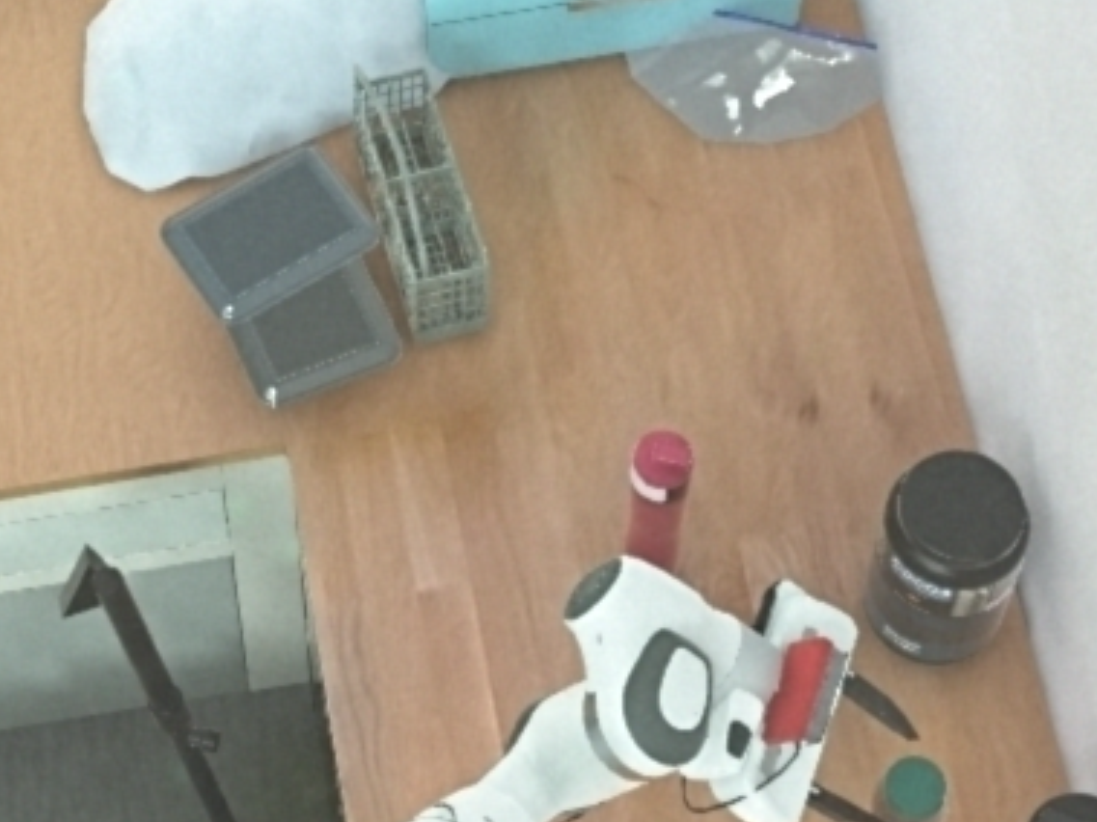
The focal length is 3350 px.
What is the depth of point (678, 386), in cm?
332.0
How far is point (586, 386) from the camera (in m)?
3.327
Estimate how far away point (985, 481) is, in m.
2.999
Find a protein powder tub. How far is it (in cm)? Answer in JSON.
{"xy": [907, 600], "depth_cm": 304.9}
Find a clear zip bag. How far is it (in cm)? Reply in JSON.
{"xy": [754, 65], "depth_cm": 344.8}
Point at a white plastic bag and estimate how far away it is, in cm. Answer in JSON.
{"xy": [189, 44], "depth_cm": 339.8}
